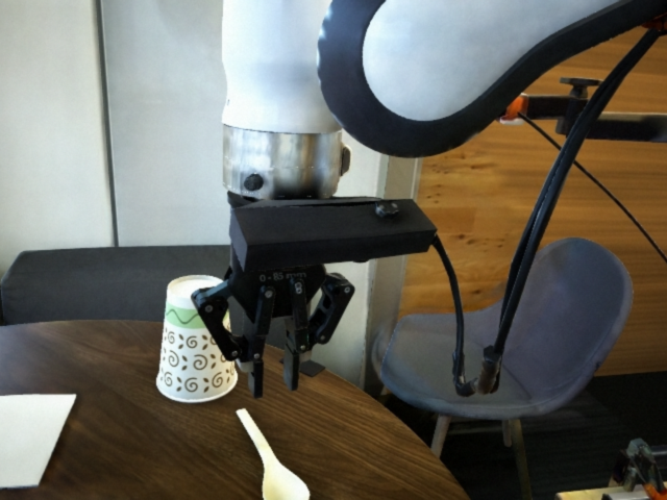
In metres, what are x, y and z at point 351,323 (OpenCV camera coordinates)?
(0.074, 0.298, 2.133)

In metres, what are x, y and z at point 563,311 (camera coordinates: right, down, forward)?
(0.838, 0.226, 1.931)

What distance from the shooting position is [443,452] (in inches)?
79.01

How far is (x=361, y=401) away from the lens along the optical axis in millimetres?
568

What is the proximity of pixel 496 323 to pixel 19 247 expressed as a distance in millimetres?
1673

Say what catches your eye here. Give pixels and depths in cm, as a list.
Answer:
- cream spoon [276,478]: 44.7 cm

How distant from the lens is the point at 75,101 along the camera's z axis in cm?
159.3

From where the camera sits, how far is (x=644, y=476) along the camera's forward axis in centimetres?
69.7

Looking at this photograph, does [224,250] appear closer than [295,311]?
No

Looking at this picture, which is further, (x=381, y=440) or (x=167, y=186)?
(x=167, y=186)

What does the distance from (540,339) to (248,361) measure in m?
1.729

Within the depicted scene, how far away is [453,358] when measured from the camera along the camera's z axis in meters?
0.406

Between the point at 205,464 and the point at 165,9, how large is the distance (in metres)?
1.470

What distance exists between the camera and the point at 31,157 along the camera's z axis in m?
1.619

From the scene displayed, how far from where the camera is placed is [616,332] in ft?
5.145

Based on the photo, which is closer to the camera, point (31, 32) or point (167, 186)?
point (31, 32)

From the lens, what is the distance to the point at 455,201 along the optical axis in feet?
6.738

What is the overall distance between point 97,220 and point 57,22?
606 mm
